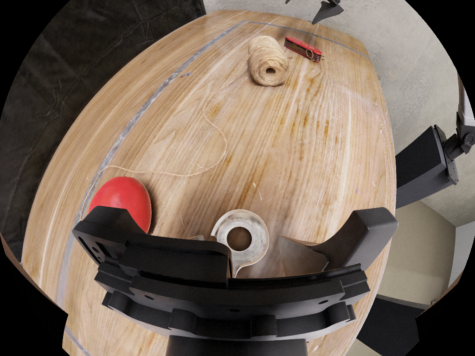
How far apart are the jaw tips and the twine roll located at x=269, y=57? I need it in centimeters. 25.7 centimeters
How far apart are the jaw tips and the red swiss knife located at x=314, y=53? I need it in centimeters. 41.5 centimeters
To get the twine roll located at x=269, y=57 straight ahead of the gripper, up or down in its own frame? up
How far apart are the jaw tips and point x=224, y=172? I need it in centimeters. 8.8 centimeters
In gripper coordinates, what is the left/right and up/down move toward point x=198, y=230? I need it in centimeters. left 5.0 centimeters / down 1.5 centimeters
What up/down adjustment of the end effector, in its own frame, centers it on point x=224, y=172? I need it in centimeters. up 3.1 centimeters
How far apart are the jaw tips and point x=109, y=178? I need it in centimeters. 22.6 centimeters
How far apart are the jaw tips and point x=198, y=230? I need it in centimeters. 5.7 centimeters
